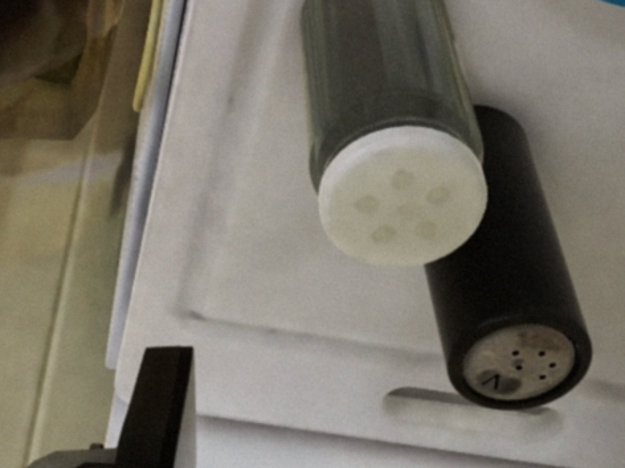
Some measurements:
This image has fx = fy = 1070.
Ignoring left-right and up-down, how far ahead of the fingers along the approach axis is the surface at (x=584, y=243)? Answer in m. 0.201 meters
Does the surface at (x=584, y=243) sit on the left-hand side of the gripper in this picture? no
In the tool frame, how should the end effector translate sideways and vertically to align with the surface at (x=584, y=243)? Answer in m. right 0.081 meters; down 0.047 meters
